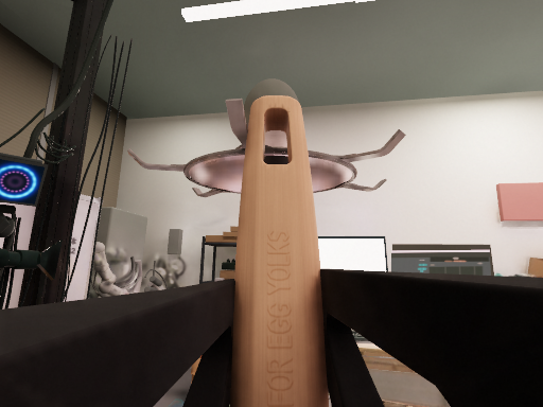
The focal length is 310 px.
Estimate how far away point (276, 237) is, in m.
0.079
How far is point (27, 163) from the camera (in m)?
0.801
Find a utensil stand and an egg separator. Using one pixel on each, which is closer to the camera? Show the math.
Utensil stand: at (217, 169), depth ≈ 15.8 cm
Egg separator: at (272, 326), depth ≈ 7.1 cm
Depths: 7.1 < 15.8
Closer to the camera: egg separator
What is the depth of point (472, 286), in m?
0.023
